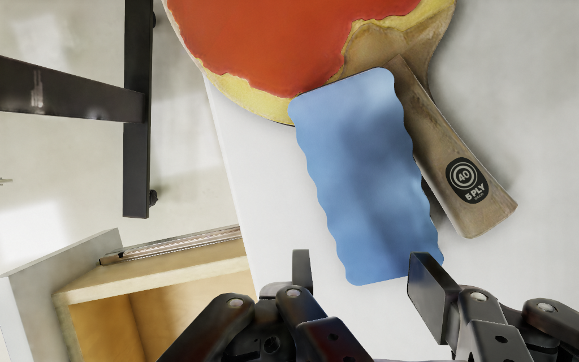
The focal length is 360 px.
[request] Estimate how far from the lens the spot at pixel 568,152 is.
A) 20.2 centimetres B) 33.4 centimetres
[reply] A) 20.2 centimetres
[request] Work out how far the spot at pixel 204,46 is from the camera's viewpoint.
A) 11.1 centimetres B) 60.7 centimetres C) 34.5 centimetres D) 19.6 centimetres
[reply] D) 19.6 centimetres
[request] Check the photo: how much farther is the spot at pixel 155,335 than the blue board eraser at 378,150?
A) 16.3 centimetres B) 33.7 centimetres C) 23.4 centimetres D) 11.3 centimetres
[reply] C) 23.4 centimetres
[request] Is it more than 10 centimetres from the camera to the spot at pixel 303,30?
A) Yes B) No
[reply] A) Yes
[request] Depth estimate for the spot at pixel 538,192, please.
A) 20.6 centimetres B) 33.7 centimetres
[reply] A) 20.6 centimetres
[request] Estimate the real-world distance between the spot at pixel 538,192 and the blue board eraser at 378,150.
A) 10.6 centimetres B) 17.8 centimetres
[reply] A) 10.6 centimetres
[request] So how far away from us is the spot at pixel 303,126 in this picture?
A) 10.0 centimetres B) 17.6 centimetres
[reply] B) 17.6 centimetres
